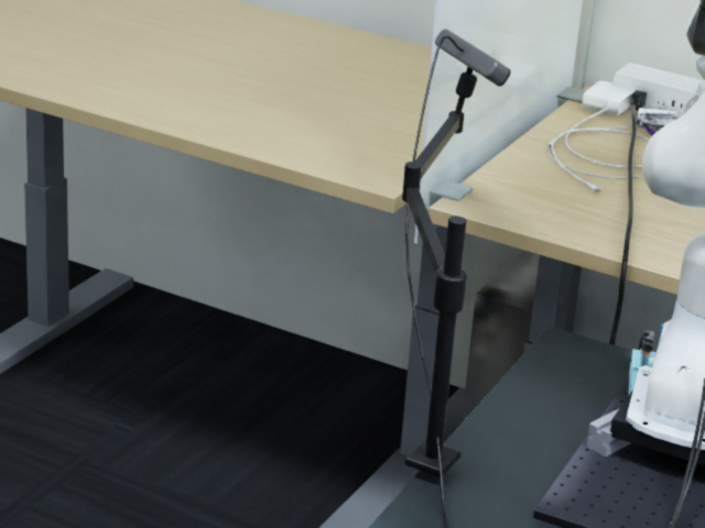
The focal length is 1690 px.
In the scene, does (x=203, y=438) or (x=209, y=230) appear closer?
(x=203, y=438)

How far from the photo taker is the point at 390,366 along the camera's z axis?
153.78 inches

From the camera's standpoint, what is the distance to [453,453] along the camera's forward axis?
227.0 centimetres

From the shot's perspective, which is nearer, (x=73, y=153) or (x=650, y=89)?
(x=650, y=89)

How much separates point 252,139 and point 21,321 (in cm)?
114.4

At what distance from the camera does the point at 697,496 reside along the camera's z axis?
223.4 centimetres

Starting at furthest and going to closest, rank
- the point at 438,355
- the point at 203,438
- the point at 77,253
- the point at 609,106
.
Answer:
the point at 77,253 > the point at 203,438 > the point at 609,106 > the point at 438,355

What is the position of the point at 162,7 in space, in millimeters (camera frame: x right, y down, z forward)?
(-406, -549, 3605)

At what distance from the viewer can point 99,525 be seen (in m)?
3.294

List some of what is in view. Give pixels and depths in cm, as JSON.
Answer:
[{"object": "white power adapter", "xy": [599, 99], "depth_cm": 320.3}, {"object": "black power cable", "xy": [637, 103], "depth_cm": 319.4}]

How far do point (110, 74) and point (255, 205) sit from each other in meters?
0.765

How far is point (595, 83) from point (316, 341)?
3.257 feet

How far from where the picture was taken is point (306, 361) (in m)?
3.904

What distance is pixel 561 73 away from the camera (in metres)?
3.265

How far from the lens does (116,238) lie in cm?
417.3

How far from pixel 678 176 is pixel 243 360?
1853 millimetres

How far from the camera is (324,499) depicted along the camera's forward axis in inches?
134.55

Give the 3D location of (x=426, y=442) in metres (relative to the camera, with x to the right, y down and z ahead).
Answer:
(0.099, 0.239, 2.253)
